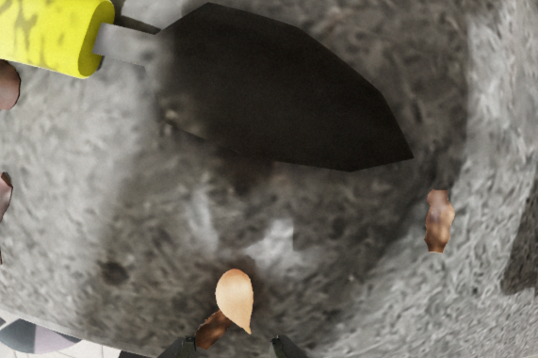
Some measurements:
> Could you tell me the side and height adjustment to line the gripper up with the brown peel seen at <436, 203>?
right: 8 cm; up: 3 cm
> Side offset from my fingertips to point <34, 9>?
left: 6 cm
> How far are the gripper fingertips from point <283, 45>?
10 cm
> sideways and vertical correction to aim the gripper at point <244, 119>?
right: 0 cm; up: 6 cm
